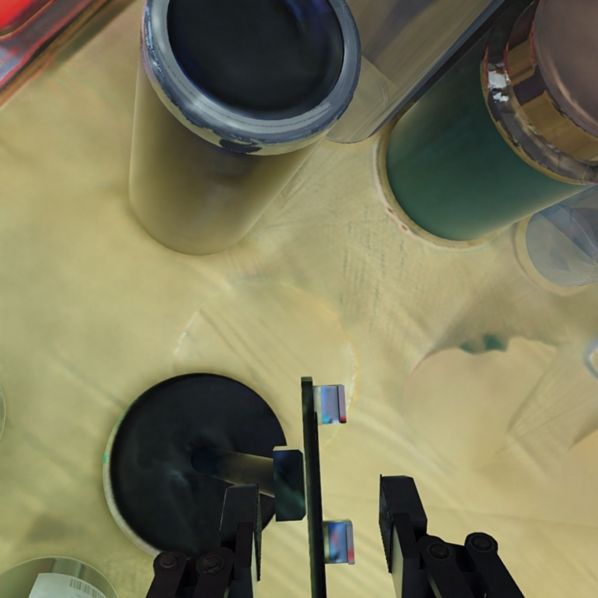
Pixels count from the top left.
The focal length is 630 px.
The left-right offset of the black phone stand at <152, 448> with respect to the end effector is 8 centimeters to the left.
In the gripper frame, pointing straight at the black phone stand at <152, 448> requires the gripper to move down.
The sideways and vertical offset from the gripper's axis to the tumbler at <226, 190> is 3 centimeters to the left and 6 centimeters up.
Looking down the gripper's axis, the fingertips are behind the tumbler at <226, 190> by 11 centimeters.
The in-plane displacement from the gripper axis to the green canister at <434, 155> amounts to 8 centimeters to the right and 6 centimeters up.
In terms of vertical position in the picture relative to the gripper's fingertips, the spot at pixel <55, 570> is further down.
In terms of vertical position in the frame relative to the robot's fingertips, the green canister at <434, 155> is further up.
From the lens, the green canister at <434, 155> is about 35 centimeters away.
